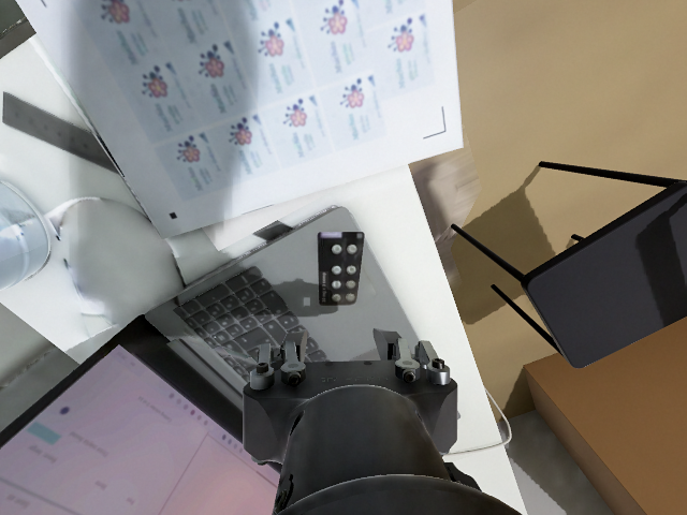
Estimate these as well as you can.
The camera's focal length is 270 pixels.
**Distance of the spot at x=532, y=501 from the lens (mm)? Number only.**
1327

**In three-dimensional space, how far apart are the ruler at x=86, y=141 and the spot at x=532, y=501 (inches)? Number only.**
81.8

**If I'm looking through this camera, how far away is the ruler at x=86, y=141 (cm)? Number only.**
22.5

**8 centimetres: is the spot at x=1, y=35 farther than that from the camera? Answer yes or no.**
Yes

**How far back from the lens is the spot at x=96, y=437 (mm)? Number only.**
232

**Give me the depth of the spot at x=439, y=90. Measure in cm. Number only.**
22.1

